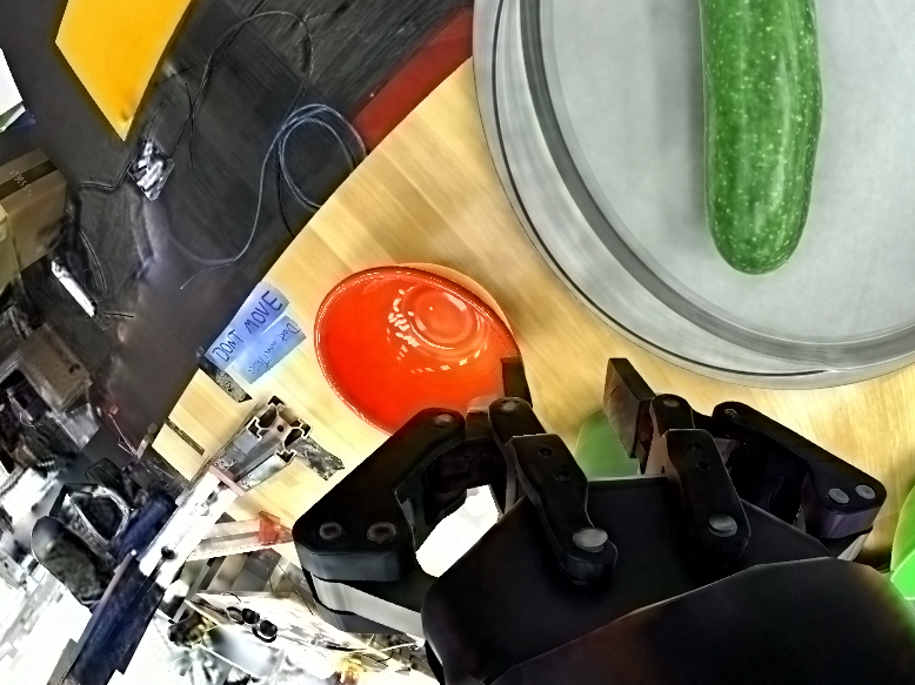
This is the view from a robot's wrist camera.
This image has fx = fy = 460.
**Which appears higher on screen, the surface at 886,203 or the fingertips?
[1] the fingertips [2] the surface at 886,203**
2

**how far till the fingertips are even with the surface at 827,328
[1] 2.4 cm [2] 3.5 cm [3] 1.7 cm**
2

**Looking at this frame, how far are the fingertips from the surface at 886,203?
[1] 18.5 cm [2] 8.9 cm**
1

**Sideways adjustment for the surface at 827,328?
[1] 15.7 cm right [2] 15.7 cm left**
1

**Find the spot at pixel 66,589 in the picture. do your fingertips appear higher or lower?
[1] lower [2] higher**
2

